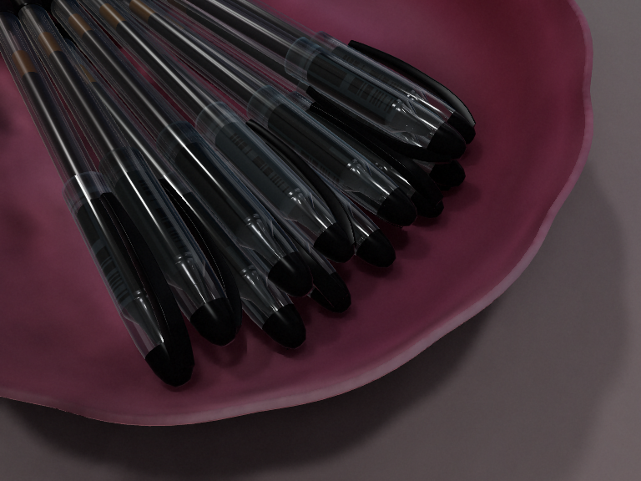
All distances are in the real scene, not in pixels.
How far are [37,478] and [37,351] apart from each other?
0.04 m

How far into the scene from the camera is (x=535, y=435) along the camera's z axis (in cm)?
13.9

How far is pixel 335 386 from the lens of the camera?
92 millimetres

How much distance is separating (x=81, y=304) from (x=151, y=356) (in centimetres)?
4.0

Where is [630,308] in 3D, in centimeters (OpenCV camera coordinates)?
(9.7, 2.1, 15.6)

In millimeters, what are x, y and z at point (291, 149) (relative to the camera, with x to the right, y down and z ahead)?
(-8, -25, 138)

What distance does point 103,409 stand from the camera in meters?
0.09

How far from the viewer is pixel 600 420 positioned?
14.1 cm

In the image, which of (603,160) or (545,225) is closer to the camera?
(545,225)

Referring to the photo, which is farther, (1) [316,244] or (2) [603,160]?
(2) [603,160]

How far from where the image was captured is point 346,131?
0.14 meters

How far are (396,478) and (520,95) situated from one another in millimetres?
117

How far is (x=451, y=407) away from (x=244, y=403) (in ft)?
0.24

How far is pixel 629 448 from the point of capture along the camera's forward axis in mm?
138

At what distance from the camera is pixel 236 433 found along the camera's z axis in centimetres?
14.0

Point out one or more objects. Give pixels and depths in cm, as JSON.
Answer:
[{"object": "pen", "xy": [83, 98], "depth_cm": 13.9}]

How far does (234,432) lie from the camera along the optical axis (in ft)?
0.46

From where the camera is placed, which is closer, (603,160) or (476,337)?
(476,337)
